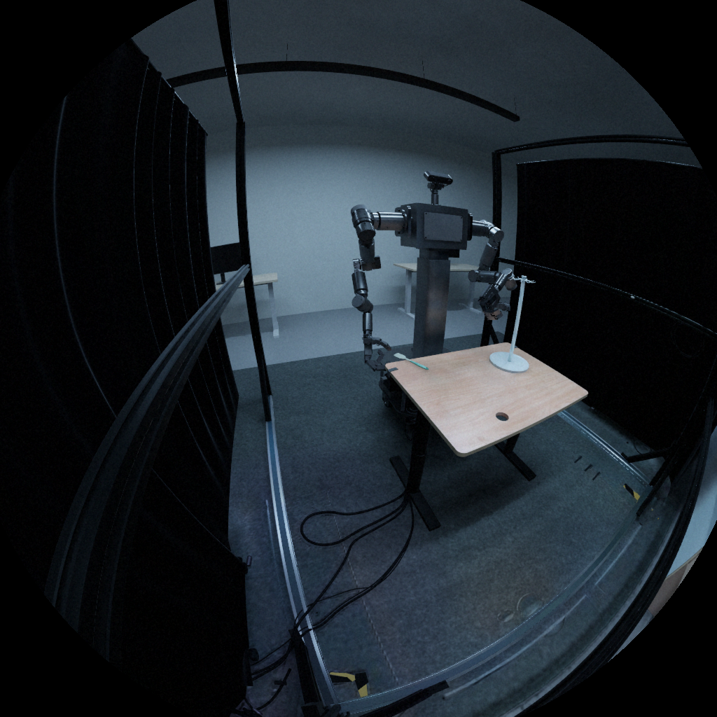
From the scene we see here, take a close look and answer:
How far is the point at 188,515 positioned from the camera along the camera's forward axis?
625 mm

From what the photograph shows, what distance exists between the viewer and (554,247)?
1.806 m

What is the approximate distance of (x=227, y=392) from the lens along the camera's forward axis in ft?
5.527

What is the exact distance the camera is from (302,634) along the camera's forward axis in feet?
1.896

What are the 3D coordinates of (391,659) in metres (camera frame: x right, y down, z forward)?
(0.113, 1.042, 0.513)

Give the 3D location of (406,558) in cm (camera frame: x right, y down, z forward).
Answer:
(20.2, 84.4, 91.6)

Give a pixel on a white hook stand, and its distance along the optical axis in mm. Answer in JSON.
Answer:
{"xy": [503, 364], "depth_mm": 1157}

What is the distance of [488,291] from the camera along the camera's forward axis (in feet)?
3.903

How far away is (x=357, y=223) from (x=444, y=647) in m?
1.772

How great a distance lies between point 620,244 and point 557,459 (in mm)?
1608

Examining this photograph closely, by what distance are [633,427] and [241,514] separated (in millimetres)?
2661

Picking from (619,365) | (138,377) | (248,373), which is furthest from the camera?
(248,373)

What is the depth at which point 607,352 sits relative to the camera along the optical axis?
4.927 feet

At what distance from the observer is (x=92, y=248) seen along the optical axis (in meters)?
0.418

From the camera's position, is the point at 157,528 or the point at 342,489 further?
the point at 342,489

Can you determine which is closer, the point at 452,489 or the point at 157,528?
the point at 157,528

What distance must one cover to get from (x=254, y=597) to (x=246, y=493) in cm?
58.5

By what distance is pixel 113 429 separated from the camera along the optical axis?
17.2cm
